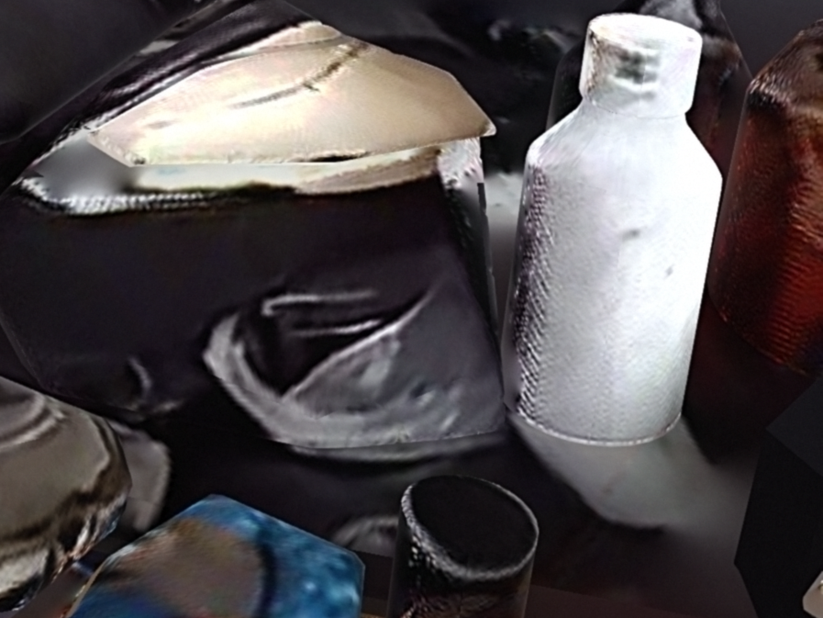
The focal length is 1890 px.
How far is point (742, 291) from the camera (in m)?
0.511
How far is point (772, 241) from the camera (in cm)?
49.6
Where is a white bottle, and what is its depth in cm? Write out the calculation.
Pixel: (603, 338)
Edge pixels: (580, 443), (629, 137)
Size in the image = √((629 - 580)² + (443 - 137)²) = 310 px
Real size ≈ 7.8 cm
Distance = focal length · real size / size in the image = 1890 · 7.8 / 310 = 47.6 cm
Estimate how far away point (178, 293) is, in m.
0.473
